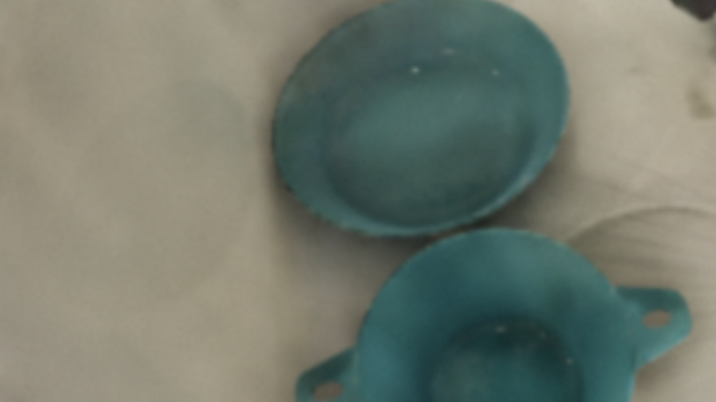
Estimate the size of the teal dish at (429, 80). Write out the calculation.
Physical size ≈ 14.6 cm
Opposite edges: (276, 163), (565, 67)
Size in pixels = √((565 - 276)² + (163 - 67)²) = 305 px
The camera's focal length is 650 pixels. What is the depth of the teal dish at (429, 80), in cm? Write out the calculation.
Depth = focal length × physical size / size in pixels = 650 × 14.6 / 305 = 31.1 cm
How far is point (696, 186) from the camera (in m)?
0.284
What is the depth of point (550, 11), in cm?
34.6
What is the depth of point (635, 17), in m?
0.330
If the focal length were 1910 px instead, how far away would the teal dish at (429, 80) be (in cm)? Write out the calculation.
Depth = focal length × physical size / size in pixels = 1910 × 14.6 / 305 = 91.4 cm
